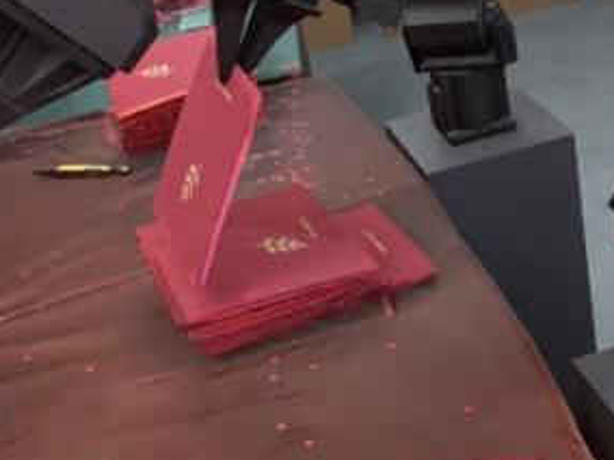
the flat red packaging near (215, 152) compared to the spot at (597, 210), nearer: The flat red packaging near (215, 152)
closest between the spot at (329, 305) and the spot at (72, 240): The spot at (329, 305)
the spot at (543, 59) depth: 266 centimetres
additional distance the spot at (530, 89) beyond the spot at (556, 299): 142 centimetres
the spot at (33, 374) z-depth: 85 centimetres
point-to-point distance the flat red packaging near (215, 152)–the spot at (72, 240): 30 centimetres
